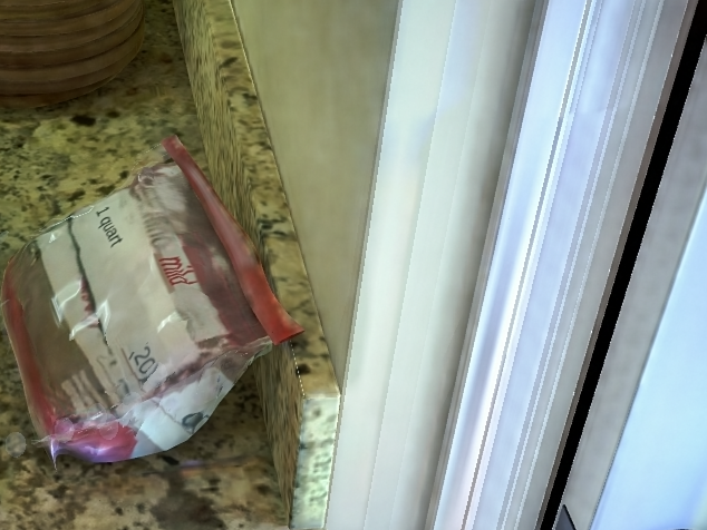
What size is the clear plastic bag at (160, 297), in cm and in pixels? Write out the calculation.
True size: about 15.4 cm
Endpoints: (21, 397), (248, 235)
Size in the image = sqrt((248 - 21)^2 + (397 - 235)^2) = 279 px
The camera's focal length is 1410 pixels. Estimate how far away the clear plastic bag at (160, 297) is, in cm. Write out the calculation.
Distance = focal length * true size / size in the image = 1410 * 15.4 / 279 = 77.8 cm
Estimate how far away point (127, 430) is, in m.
0.756
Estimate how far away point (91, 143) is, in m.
1.009
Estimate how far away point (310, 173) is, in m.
0.744
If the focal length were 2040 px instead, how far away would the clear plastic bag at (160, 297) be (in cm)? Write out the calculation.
Distance = focal length * true size / size in the image = 2040 * 15.4 / 279 = 112.6 cm
